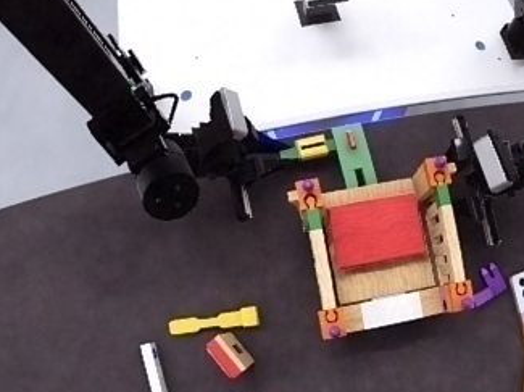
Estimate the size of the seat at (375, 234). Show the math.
Actual size ≈ 13.7 cm
Endpoints: (366, 185), (388, 298)
Apparent size = √((388 − 366)² + (298 − 185)²) = 115 px
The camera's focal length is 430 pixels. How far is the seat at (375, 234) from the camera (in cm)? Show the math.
Distance = focal length × actual size / apparent size = 430 × 13.7 / 115 = 51.2 cm
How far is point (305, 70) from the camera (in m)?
0.593
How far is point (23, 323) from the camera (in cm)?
61.2
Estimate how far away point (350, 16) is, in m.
0.598
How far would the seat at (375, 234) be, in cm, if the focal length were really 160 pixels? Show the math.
Distance = focal length × actual size / apparent size = 160 × 13.7 / 115 = 19.1 cm
